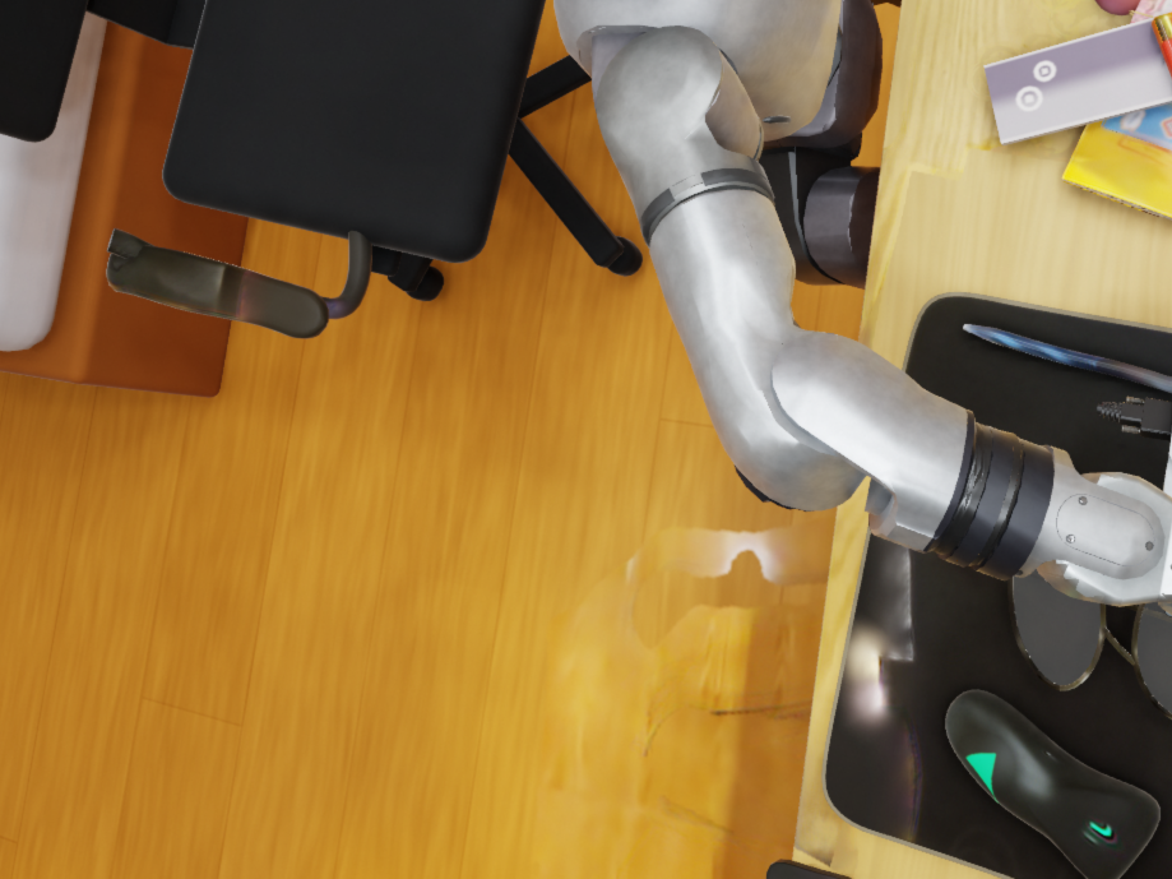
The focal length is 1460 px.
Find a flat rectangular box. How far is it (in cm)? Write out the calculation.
Pixel: (1119, 79)
Endpoints: (1070, 41), (1091, 123)
Size in pixels = √((1091 − 1070)² + (123 − 41)²) = 85 px
Actual size ≈ 5.7 cm
Distance from the camera = focal length × actual size / size in pixels = 1460 × 5.7 / 85 = 97.9 cm
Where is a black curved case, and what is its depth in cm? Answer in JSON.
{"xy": [1108, 843], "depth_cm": 86.2}
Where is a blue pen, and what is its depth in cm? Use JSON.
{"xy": [1102, 365], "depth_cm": 91.9}
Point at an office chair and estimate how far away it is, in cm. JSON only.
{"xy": [304, 73], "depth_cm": 160.2}
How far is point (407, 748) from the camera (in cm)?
196.8
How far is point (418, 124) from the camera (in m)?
1.528
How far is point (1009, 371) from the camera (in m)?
0.952
